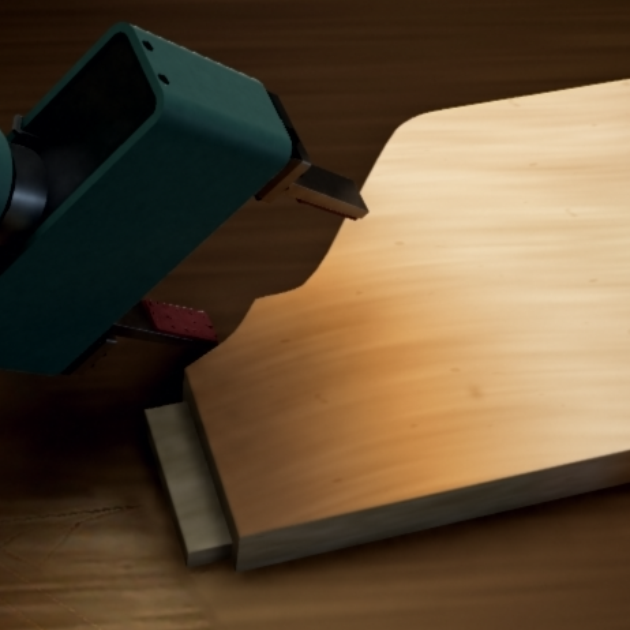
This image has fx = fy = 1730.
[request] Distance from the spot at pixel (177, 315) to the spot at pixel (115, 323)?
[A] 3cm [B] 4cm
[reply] B
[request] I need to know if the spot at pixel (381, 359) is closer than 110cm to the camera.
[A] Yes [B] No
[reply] A
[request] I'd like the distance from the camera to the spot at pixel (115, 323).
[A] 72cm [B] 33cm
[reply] A
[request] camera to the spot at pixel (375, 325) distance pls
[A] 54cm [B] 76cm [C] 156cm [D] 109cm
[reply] B
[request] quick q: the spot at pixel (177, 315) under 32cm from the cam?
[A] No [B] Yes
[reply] A
